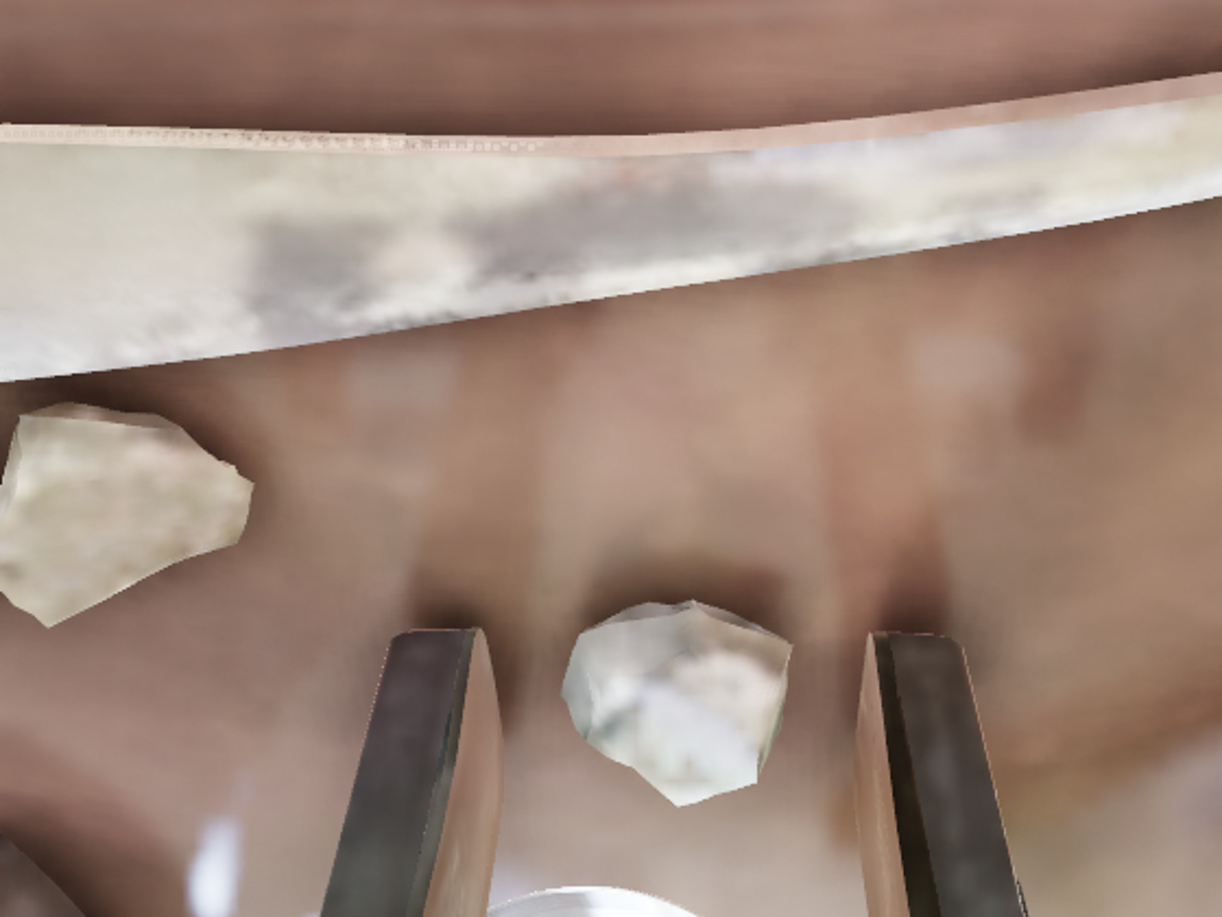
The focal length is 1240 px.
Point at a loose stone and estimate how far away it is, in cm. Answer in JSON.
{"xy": [681, 706], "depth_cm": 9.6}
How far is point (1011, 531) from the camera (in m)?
0.095
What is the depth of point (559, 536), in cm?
9.6
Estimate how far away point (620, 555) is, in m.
0.097
